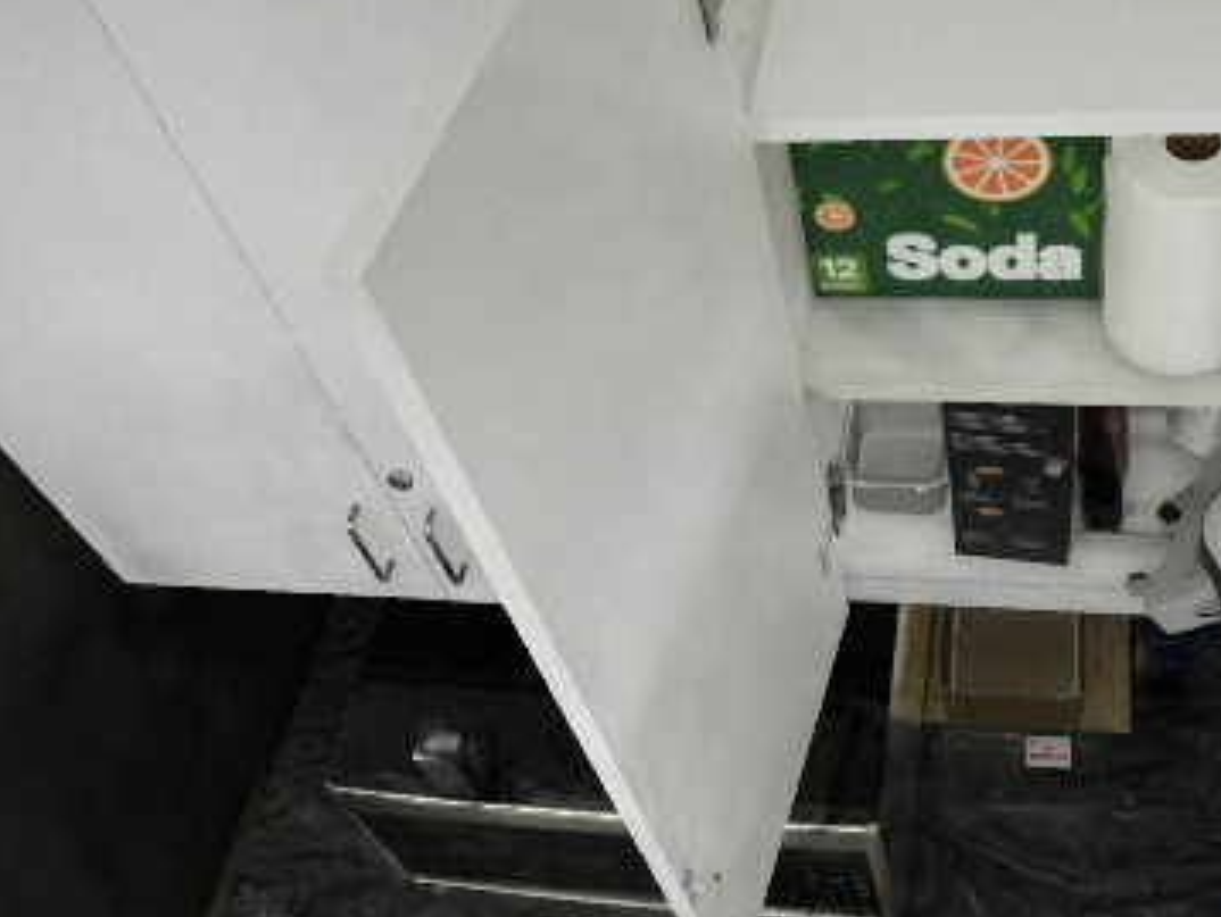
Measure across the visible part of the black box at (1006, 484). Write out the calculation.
True size ≈ 11.1 cm
Opposite edges: (948, 484), (1074, 484)
Apparent size = 1074 - 948 = 126 px
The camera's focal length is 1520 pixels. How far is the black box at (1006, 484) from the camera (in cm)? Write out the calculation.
Distance = focal length · true size / apparent size = 1520 · 11.1 / 126 = 133.9 cm
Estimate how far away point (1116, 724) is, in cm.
189.7
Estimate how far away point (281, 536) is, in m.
1.569
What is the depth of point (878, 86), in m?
1.039
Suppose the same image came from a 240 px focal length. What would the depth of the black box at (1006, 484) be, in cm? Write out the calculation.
Distance = focal length · true size / apparent size = 240 · 11.1 / 126 = 21.1 cm
